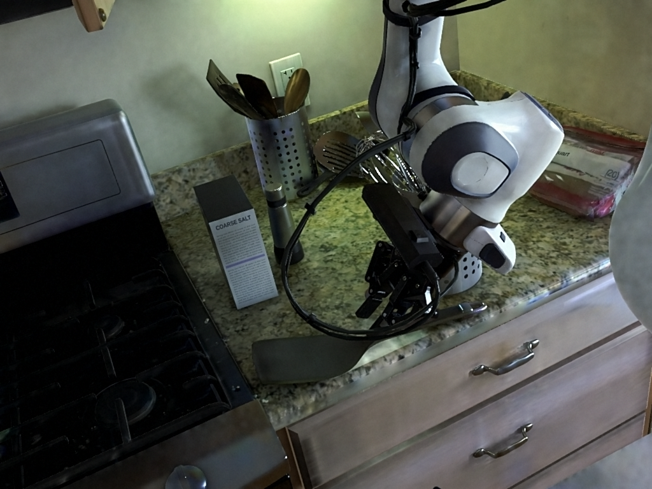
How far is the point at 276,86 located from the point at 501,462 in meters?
0.838

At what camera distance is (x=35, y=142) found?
104.9cm

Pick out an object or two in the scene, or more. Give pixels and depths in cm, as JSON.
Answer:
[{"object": "slotted metal utensil", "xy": [317, 149], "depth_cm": 91.0}, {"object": "salt box", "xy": [232, 216], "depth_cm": 95.8}, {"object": "wooden utensils", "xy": [262, 95], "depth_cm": 117.1}, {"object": "black spatula", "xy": [335, 352], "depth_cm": 90.8}, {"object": "gas stove", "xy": [44, 418], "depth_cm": 86.6}]

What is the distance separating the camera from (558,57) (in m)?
1.211

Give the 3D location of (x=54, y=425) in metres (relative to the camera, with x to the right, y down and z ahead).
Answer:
(-0.382, 0.255, 0.914)

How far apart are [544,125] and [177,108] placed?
31.50 inches

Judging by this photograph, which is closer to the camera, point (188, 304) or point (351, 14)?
point (188, 304)

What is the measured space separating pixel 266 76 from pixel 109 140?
376mm

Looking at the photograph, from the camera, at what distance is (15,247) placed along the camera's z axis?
1.087 meters

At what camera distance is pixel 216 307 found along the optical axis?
1.051m

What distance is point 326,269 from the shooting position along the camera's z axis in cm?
109.1

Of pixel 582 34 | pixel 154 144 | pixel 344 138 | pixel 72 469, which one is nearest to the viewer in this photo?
pixel 72 469

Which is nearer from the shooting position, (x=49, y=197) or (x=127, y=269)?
(x=49, y=197)

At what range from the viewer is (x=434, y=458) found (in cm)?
103.9

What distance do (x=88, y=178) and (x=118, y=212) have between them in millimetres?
81

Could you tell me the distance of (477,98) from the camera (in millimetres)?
1459

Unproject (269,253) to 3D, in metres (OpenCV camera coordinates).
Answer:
(-0.102, 0.015, 1.164)

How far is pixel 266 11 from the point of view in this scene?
4.165ft
